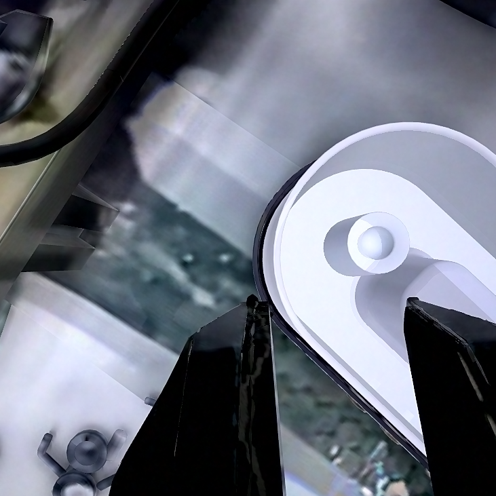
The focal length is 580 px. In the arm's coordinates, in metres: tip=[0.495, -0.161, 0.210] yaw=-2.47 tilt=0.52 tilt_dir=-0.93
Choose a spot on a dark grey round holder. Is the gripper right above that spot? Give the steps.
Dark grey round holder: pixel (85, 459)
Going straight down, the gripper lands at: (295, 285)
Gap right in the picture ≈ -0.093 m
Gap up in the picture ≈ -0.075 m
Picture right, in the arm's axes = (cos(yaw), sin(yaw)) = (cos(-2.47), sin(-2.47)) = (-0.783, -0.622)
Picture up, in the arm's axes = (-sin(yaw), cos(yaw)) = (0.622, -0.783)
Move = gap right × picture right + gap up × picture up = -0.093 × (-0.783, -0.622) + (-0.075) × (0.622, -0.783) = (0.026, 0.117) m
Goal = tip + move = (0.495, -0.161) + (0.026, 0.117) = (0.521, -0.044) m
Length of the move = √(0.026² + 0.117²) = 0.120 m
Lined up (within 0.02 m)? 0.120 ≥ 0.02, so no
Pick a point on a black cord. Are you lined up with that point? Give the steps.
Black cord: pixel (19, 155)
Going straight down, the gripper lands at: (295, 285)
Gap right in the picture ≈ -0.059 m
Gap up in the picture ≈ 0.032 m
Picture right, in the arm's axes = (cos(yaw), sin(yaw)) = (cos(-2.47), sin(-2.47)) = (-0.783, -0.622)
Picture up, in the arm's axes = (-sin(yaw), cos(yaw)) = (0.622, -0.783)
Move = gap right × picture right + gap up × picture up = -0.059 × (-0.783, -0.622) + 0.032 × (0.622, -0.783) = (0.066, 0.012) m
Goal = tip + move = (0.495, -0.161) + (0.066, 0.012) = (0.561, -0.149) m
Length of the move = √(0.066² + 0.012²) = 0.067 m
Lined up (within 0.02 m)? 0.067 ≥ 0.02, so no
